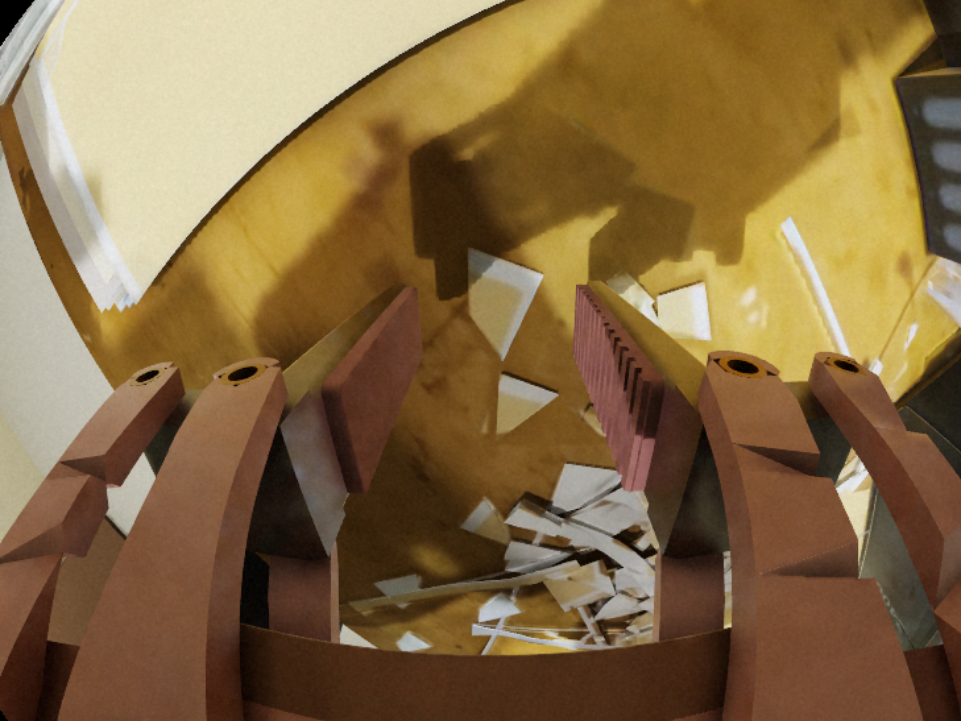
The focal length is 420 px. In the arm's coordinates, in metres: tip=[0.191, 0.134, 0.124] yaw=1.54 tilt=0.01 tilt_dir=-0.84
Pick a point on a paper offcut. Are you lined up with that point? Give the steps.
Paper offcut: pixel (500, 307)
Spot straight below the gripper: (498, 294)
Error right in the image ≈ 0.000 m
Error up in the image ≈ -0.005 m
Image right, in the arm's axes = (cos(yaw), sin(yaw)) = (cos(1.54), sin(1.54)) = (0.031, 1.000)
Image up, in the arm's axes = (-sin(yaw), cos(yaw)) = (-1.000, 0.031)
Move = error right * image right + error up * image up = 0.000 * (0.031, 1.000) + (-0.005) * (-1.000, 0.031) = (0.005, 0.000) m
New position = tip + move = (0.191, 0.134) + (0.005, 0.000) = (0.196, 0.134) m
Length of the move = sqrt(0.005^2 + 0.000^2) = 0.005 m
Lined up (within 0.02 m)? 0.005 < 0.02, so yes
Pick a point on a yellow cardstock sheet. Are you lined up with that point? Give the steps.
Yellow cardstock sheet: pixel (273, 5)
Spot straight below the gripper: (498, 294)
Error right in the image ≈ -0.068 m
Error up in the image ≈ 0.103 m
Image right, in the arm's axes = (cos(yaw), sin(yaw)) = (cos(1.54), sin(1.54)) = (0.031, 1.000)
Image up, in the arm's axes = (-sin(yaw), cos(yaw)) = (-1.000, 0.031)
Move = error right * image right + error up * image up = -0.068 * (0.031, 1.000) + 0.103 * (-1.000, 0.031) = (-0.105, -0.065) m
New position = tip + move = (0.191, 0.134) + (-0.105, -0.065) = (0.086, 0.069) m
Length of the move = sqrt((-0.105)^2 + (-0.065)^2) = 0.123 m
Lined up (within 0.02 m)? 0.123 >= 0.02, so no
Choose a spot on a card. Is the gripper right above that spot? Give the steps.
Card: pixel (98, 264)
Spot straight below the gripper: (498, 294)
Error right in the image ≈ -0.172 m
Error up in the image ≈ 0.031 m
Image right, in the arm's axes = (cos(yaw), sin(yaw)) = (cos(1.54), sin(1.54)) = (0.031, 1.000)
Image up, in the arm's axes = (-sin(yaw), cos(yaw)) = (-1.000, 0.031)
Move = error right * image right + error up * image up = -0.172 * (0.031, 1.000) + 0.031 * (-1.000, 0.031) = (-0.036, -0.171) m
New position = tip + move = (0.191, 0.134) + (-0.036, -0.171) = (0.155, -0.037) m
Length of the move = sqrt((-0.036)^2 + (-0.171)^2) = 0.175 m
Lined up (within 0.02 m)? 0.175 >= 0.02, so no
